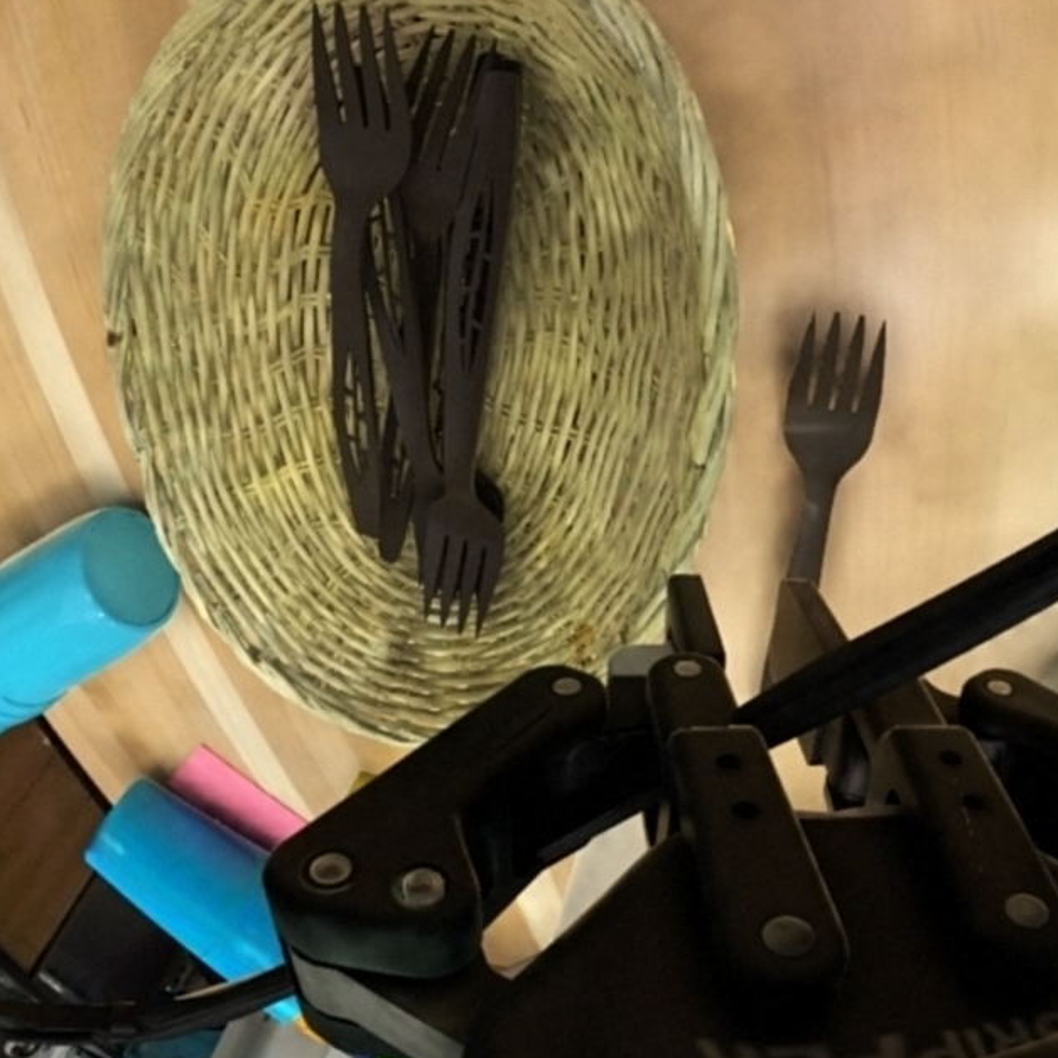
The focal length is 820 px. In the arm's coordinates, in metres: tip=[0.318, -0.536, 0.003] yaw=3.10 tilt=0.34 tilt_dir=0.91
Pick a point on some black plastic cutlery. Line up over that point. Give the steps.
Black plastic cutlery: at (495, 125)
Spot straight below the gripper: (756, 446)
Error right in the image ≈ -0.067 m
Error up in the image ≈ 0.087 m
Image right, in the arm's axes = (cos(yaw), sin(yaw)) = (cos(3.10), sin(3.10)) = (-0.999, 0.042)
Image up, in the arm's axes = (-sin(yaw), cos(yaw)) = (-0.042, -0.999)
Move = error right × image right + error up × image up = -0.067 × (-0.999, 0.042) + 0.087 × (-0.042, -0.999) = (0.063, -0.090) m
Goal = tip + move = (0.318, -0.536) + (0.063, -0.090) = (0.381, -0.626) m
Length of the move = √(0.063² + (-0.090)²) = 0.110 m
Lined up before the move (within 0.02 m)? 0.110 ≥ 0.02, so no
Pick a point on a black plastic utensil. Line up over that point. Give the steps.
Black plastic utensil: at (815, 436)
Spot straight below the gripper: (756, 446)
Error right in the image ≈ 0.016 m
Error up in the image ≈ 0.007 m
Image right, in the arm's axes = (cos(yaw), sin(yaw)) = (cos(3.10), sin(3.10)) = (-0.999, 0.042)
Image up, in the arm's axes = (-sin(yaw), cos(yaw)) = (-0.042, -0.999)
Move = error right × image right + error up × image up = 0.016 × (-0.999, 0.042) + 0.007 × (-0.042, -0.999) = (-0.016, -0.006) m
Goal = tip + move = (0.318, -0.536) + (-0.016, -0.006) = (0.302, -0.542) m
Length of the move = √((-0.016)² + (-0.006)²) = 0.017 m
Lined up before the move (within 0.02 m)? 0.017 < 0.02, so yes
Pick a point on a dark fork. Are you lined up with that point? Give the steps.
Dark fork: at (353, 152)
Spot straight below the gripper: (756, 446)
Error right in the image ≈ -0.102 m
Error up in the image ≈ 0.081 m
Image right, in the arm's axes = (cos(yaw), sin(yaw)) = (cos(3.10), sin(3.10)) = (-0.999, 0.042)
Image up, in the arm's axes = (-sin(yaw), cos(yaw)) = (-0.042, -0.999)
Move = error right × image right + error up × image up = -0.102 × (-0.999, 0.042) + 0.081 × (-0.042, -0.999) = (0.098, -0.085) m
Goal = tip + move = (0.318, -0.536) + (0.098, -0.085) = (0.416, -0.621) m
Length of the move = √(0.098² + (-0.085)²) = 0.130 m
Lined up (within 0.02 m)? 0.130 ≥ 0.02, so no
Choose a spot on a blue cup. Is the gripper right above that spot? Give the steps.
Blue cup: at (112, 593)
Spot straight below the gripper: (756, 446)
Error right in the image ≈ -0.221 m
Error up in the image ≈ -0.071 m
Image right, in the arm's axes = (cos(yaw), sin(yaw)) = (cos(3.10), sin(3.10)) = (-0.999, 0.042)
Image up, in the arm's axes = (-sin(yaw), cos(yaw)) = (-0.042, -0.999)
Move = error right × image right + error up × image up = -0.221 × (-0.999, 0.042) + (-0.071) × (-0.042, -0.999) = (0.224, 0.062) m
Goal = tip + move = (0.318, -0.536) + (0.224, 0.062) = (0.542, -0.474) m
Length of the move = √(0.224² + 0.062²) = 0.232 m
Lined up (within 0.02 m)? 0.232 ≥ 0.02, so no
